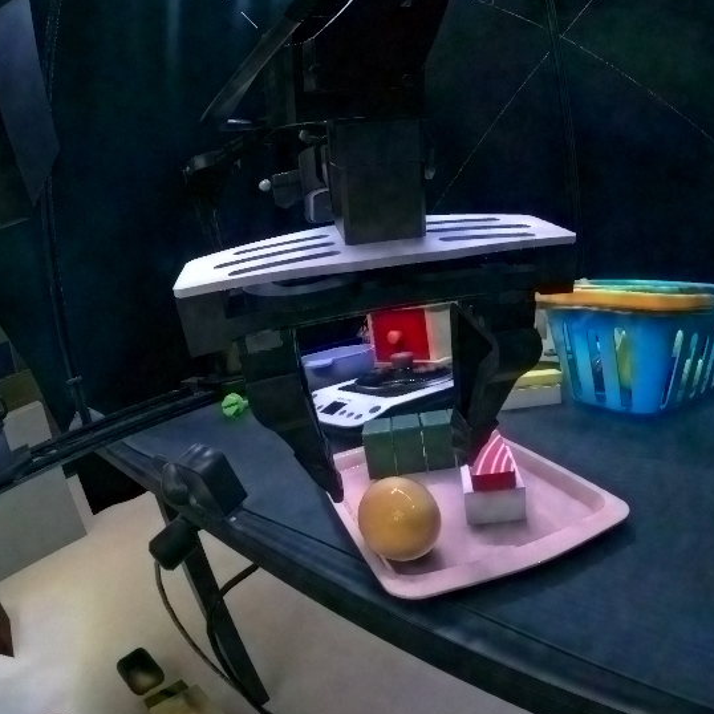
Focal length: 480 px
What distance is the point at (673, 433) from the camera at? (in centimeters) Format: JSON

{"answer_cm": 35.0}

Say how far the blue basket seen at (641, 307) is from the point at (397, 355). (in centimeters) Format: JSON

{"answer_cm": 27.2}

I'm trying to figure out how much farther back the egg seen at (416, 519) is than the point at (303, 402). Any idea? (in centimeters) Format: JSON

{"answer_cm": 4.5}

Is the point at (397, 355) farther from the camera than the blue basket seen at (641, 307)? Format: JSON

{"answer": true}

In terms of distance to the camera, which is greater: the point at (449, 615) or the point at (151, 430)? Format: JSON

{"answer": "point at (151, 430)"}

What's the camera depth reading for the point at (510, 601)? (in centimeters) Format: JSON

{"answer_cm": 18.7}

